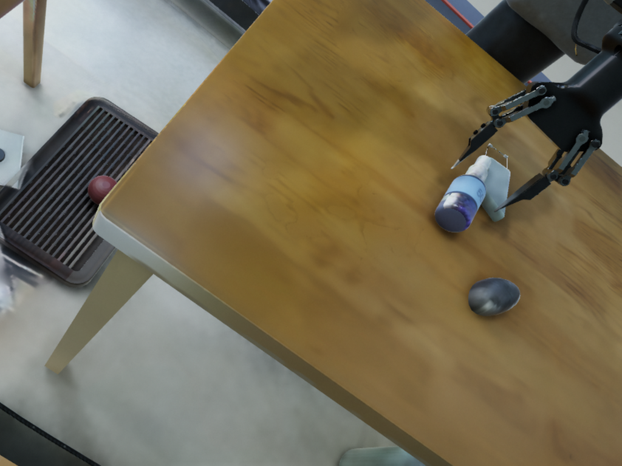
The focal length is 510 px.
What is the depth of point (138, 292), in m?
1.181
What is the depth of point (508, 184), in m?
0.634
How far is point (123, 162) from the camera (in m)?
1.272
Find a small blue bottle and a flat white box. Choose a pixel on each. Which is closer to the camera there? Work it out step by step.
Small blue bottle: at (463, 190), depth: about 56.0 cm
Flat white box: at (4, 155), depth: about 114.9 cm
Comparison: 56.0 < 114.9
Closer to the camera: small blue bottle
